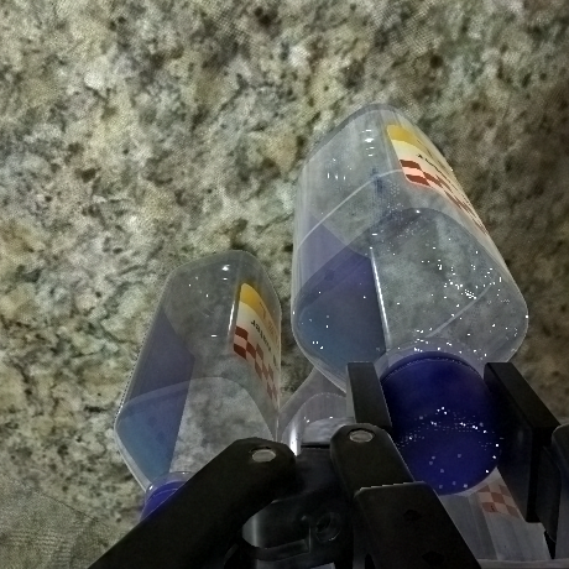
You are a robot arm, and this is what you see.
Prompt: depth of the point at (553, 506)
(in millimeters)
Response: 121 mm.

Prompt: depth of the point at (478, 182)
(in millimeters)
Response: 349 mm.

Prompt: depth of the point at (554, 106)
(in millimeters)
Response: 325 mm.

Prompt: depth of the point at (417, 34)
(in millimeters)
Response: 308 mm.

